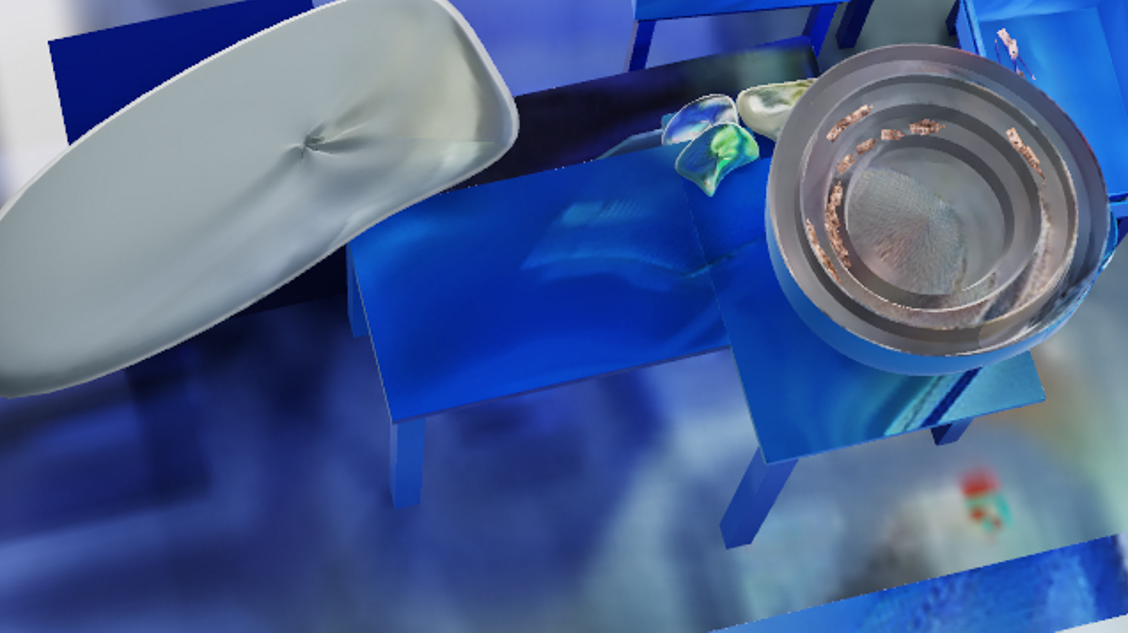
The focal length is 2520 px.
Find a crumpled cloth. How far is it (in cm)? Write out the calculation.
Position in the image: (712, 162)
Edge pixels: (688, 178), (745, 131)
Span in pixels = √((745 - 688)² + (178 - 131)²) = 74 px
Physical span ≈ 12.4 cm
Distance from the camera = focal length · physical span / span in pixels = 2520 · 12.4 / 74 = 422.3 cm
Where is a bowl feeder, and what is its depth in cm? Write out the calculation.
Position in the image: (932, 295)
Edge pixels: (769, 253), (1097, 158)
Span in pixels = √((1097 - 769)² + (253 - 158)²) = 341 px
Physical span ≈ 51.5 cm
Distance from the camera = focal length · physical span / span in pixels = 2520 · 51.5 / 341 = 380.6 cm
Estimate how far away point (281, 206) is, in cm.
391.3
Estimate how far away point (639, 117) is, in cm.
435.3
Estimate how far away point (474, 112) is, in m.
4.009
